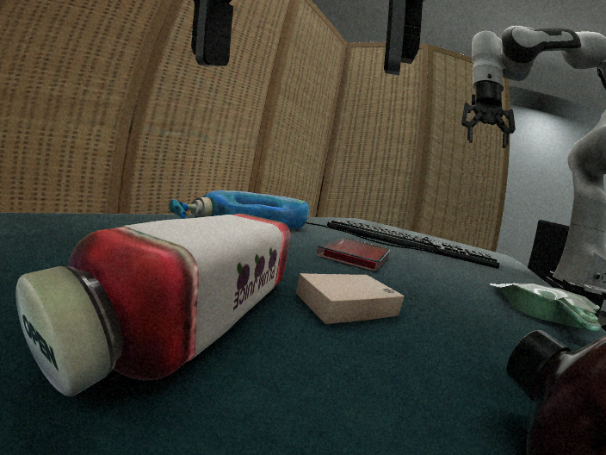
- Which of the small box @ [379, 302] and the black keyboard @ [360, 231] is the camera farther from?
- the black keyboard
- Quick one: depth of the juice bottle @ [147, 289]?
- 0.078 metres
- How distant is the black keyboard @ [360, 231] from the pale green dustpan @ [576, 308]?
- 0.515 metres
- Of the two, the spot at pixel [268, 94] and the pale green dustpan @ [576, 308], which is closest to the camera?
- the pale green dustpan @ [576, 308]
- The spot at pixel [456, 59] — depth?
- 1.080 metres
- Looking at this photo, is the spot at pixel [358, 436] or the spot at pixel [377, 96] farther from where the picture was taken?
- the spot at pixel [377, 96]
